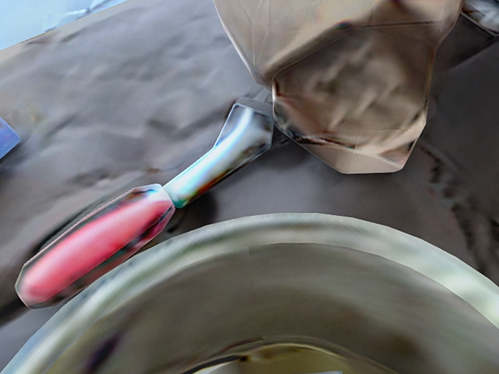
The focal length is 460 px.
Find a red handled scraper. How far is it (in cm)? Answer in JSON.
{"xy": [87, 240], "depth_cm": 19.9}
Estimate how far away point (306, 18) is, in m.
0.204
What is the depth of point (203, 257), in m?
0.086
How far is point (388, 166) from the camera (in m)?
0.242
